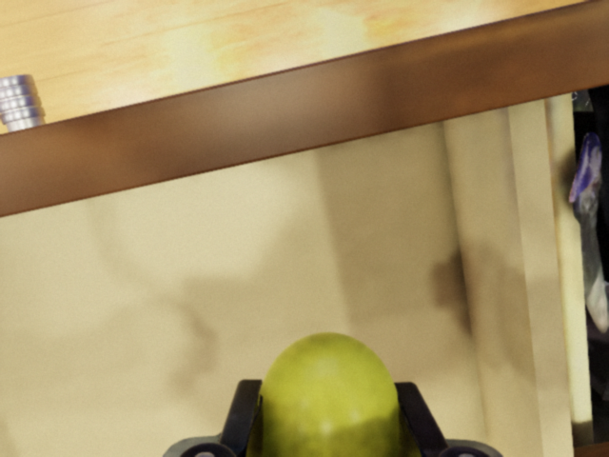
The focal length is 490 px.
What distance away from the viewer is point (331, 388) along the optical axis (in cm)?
11.6

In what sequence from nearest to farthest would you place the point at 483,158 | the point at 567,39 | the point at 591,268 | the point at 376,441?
the point at 567,39, the point at 376,441, the point at 483,158, the point at 591,268

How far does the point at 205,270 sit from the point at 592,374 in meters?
0.247

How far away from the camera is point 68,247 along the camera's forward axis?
221 mm

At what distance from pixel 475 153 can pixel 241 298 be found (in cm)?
12.0

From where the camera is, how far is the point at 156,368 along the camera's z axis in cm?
23.7

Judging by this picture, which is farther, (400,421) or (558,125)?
(558,125)

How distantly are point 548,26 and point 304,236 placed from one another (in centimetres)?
14.0

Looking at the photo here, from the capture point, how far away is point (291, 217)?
0.218 meters

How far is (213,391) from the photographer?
241 millimetres

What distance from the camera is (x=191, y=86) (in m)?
1.132

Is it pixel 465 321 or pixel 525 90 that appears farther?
pixel 465 321

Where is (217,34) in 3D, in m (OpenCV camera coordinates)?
(-0.195, -0.433, 1.104)

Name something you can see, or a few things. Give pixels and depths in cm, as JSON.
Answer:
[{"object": "plastic packaging", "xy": [587, 179], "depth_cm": 23.9}]

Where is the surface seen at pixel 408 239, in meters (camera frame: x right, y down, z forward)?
(0.047, 0.005, 0.221)

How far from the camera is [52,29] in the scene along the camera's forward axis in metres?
1.100

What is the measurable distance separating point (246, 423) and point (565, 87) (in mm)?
99

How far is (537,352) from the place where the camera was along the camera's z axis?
0.517 ft
